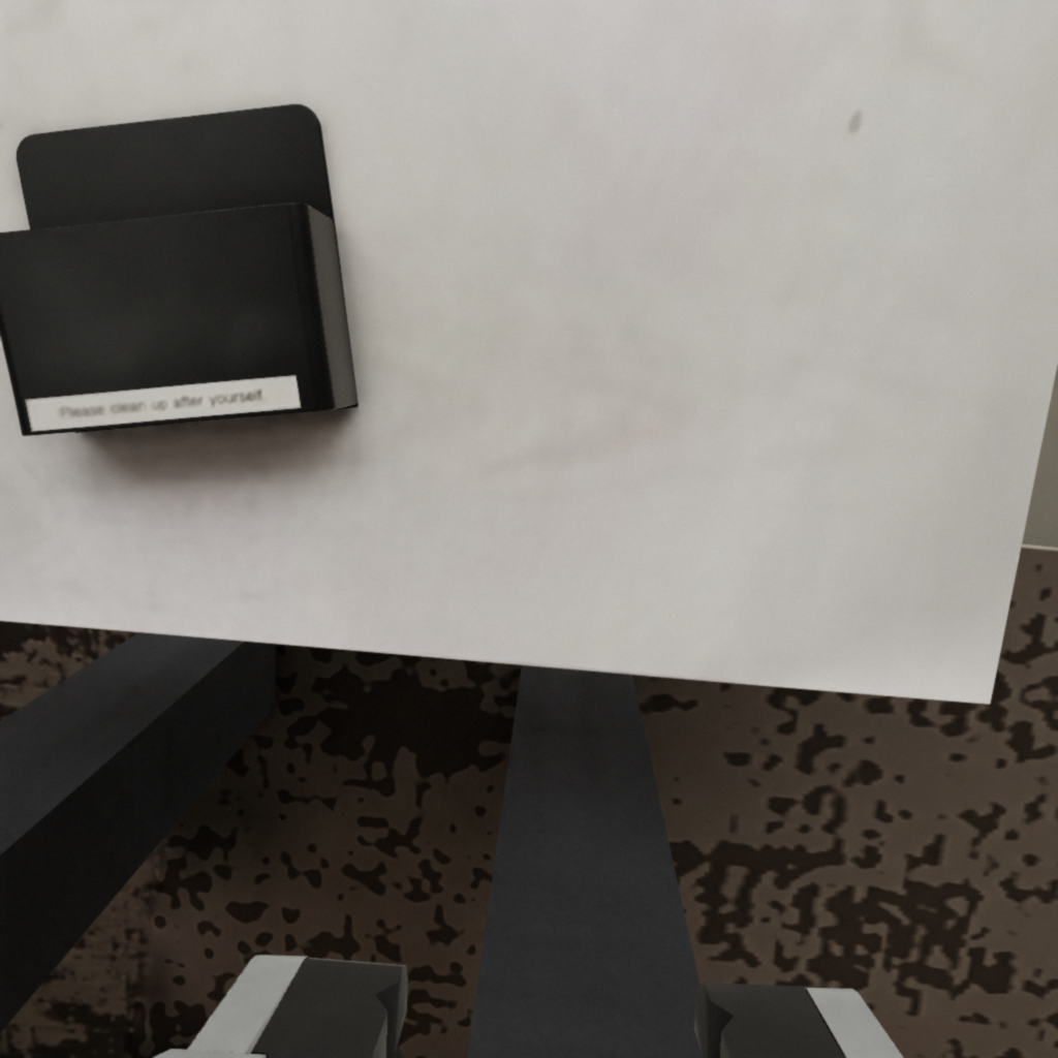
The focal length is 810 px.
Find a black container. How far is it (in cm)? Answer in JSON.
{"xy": [141, 222], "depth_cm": 28.7}
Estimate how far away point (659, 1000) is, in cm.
49.7
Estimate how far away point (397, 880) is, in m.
1.238
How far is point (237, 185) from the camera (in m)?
0.319
